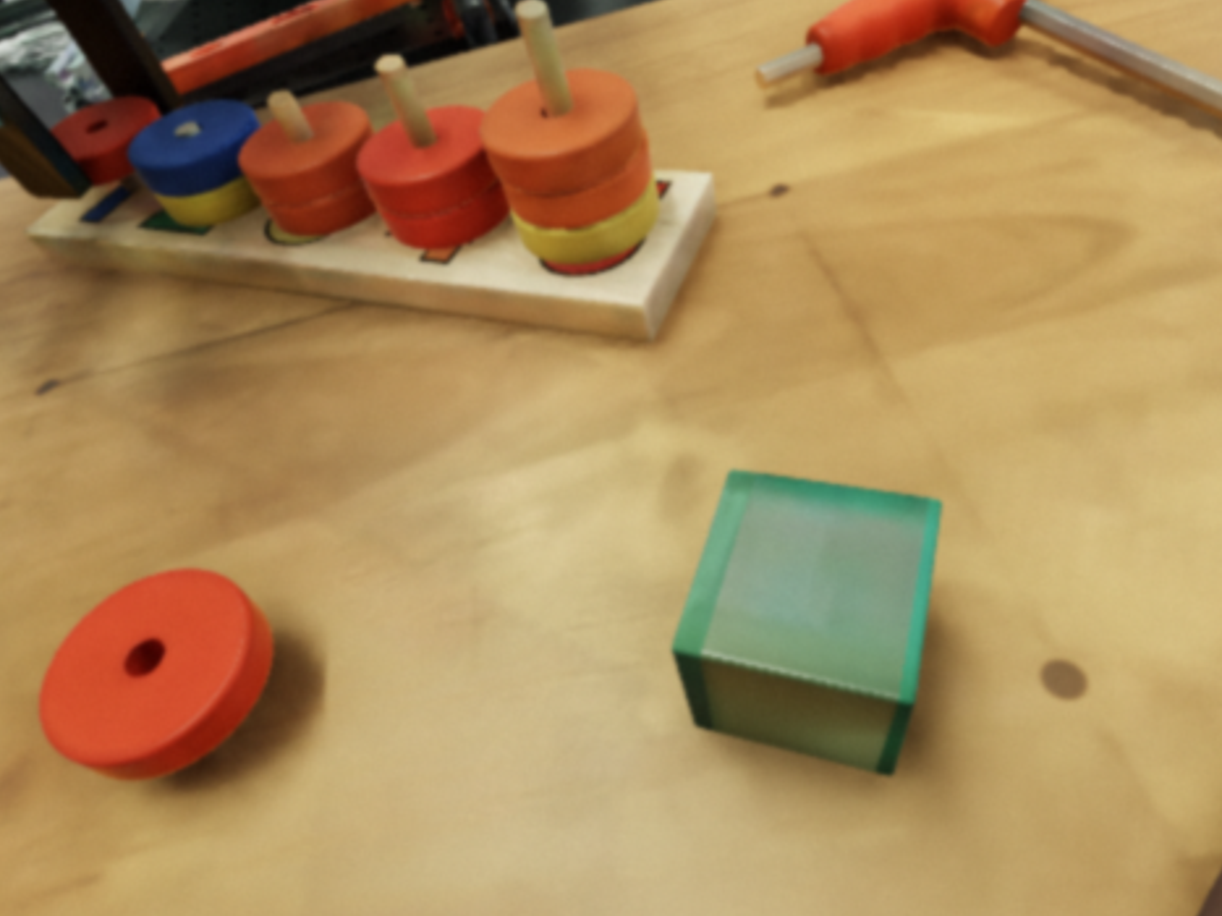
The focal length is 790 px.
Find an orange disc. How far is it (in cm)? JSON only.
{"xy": [556, 163], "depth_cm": 16.7}
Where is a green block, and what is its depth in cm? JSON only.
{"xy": [836, 608], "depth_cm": 10.7}
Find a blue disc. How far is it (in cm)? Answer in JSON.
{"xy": [171, 171], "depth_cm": 21.5}
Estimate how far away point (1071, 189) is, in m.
0.199
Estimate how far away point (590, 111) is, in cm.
17.3
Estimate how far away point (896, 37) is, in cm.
24.4
